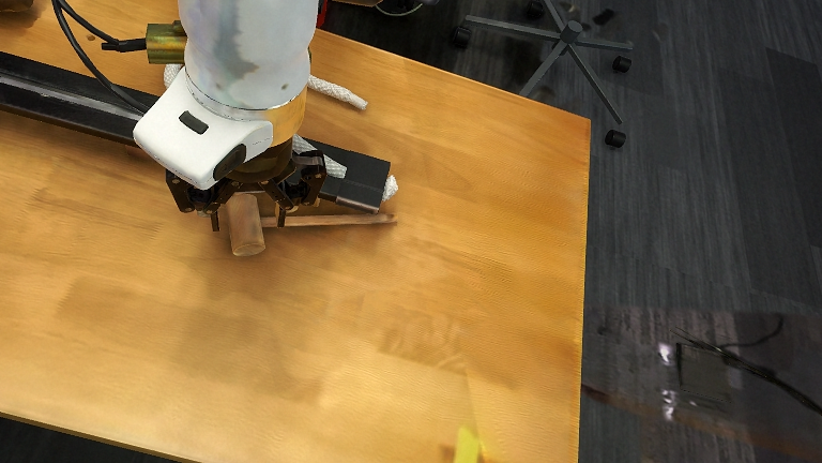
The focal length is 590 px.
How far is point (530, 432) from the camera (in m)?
0.628
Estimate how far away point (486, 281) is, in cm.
71.0
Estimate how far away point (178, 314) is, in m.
0.602
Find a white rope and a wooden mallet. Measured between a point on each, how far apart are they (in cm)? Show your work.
White rope: at (320, 84), depth ≈ 78.5 cm
Wooden mallet: at (239, 221), depth ≈ 63.9 cm
Offset in the image plane ≈ 19.6 cm
Depth offset = 78.5 - 63.9 = 14.6 cm
Straight-line distance = √(offset in the image plane² + depth offset²) = √(19.6² + 14.6²) = 24.4 cm
